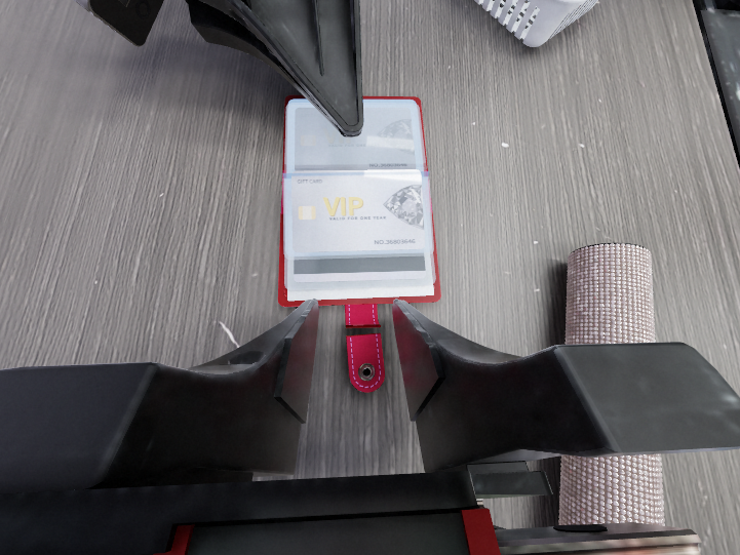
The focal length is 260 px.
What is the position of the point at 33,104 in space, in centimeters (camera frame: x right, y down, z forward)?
(-24.6, -12.6, 18.7)

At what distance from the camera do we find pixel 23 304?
15.6cm

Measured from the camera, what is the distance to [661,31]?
246 millimetres

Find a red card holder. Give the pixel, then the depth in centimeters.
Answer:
(382, 231), 17.1 centimeters

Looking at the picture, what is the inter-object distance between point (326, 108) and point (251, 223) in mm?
87

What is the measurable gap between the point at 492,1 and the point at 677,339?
30.5 centimetres

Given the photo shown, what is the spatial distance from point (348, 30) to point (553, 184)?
0.174 meters

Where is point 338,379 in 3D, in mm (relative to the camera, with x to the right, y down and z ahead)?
(-20, 63, 159)

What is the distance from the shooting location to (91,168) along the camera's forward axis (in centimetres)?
17.9

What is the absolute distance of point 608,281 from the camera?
0.149 m

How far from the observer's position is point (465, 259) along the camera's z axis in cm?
18.3

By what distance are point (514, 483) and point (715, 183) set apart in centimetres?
30.2

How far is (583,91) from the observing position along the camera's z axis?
22.4 cm

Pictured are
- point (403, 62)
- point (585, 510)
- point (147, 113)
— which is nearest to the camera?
point (585, 510)

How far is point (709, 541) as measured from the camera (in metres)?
0.154

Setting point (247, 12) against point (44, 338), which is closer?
point (247, 12)

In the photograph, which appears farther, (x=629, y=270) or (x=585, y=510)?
(x=629, y=270)

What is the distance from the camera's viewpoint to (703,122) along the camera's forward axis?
0.738ft
